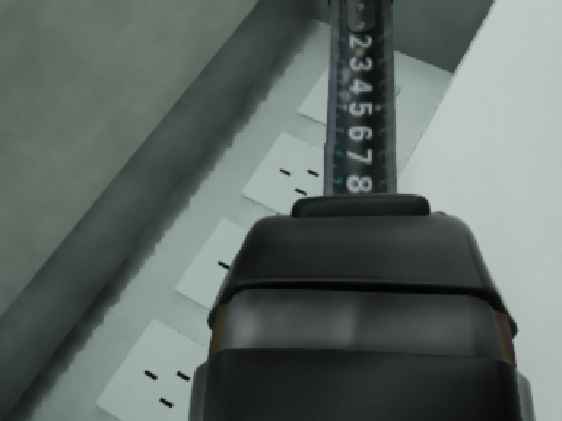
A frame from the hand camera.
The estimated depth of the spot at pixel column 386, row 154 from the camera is 0.169 metres.
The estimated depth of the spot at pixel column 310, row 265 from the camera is 0.072 metres.
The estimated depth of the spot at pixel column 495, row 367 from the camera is 0.060 metres.
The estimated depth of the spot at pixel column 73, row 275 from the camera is 0.253 metres.
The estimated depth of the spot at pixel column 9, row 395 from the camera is 0.247 metres.
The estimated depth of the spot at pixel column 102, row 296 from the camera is 0.278 metres.
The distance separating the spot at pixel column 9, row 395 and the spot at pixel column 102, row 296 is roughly 0.061 metres.
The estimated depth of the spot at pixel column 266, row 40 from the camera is 0.328 metres.
